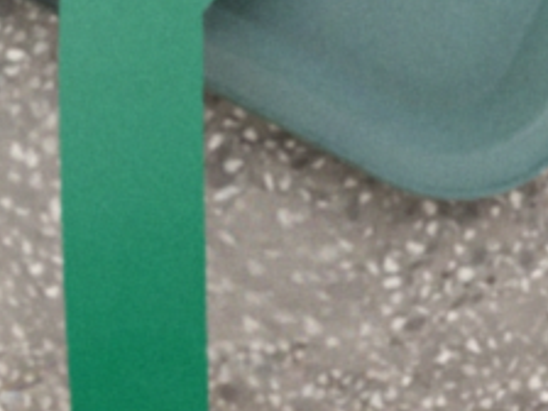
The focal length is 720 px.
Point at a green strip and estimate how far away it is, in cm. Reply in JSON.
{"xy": [121, 231], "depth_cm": 7.8}
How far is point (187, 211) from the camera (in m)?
0.079
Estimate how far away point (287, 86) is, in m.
0.146
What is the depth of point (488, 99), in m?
0.160
